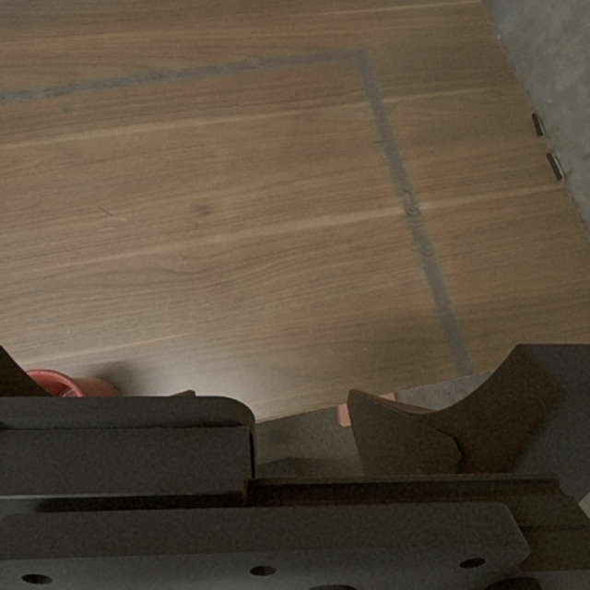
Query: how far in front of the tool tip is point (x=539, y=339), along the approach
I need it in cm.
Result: 17.9 centimeters
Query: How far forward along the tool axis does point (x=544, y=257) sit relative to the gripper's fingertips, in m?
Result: 0.256 meters
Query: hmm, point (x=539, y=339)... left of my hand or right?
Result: right
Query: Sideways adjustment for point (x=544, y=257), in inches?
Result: right by 13.5 inches
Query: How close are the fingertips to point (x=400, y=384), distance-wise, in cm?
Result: 25.0 centimeters
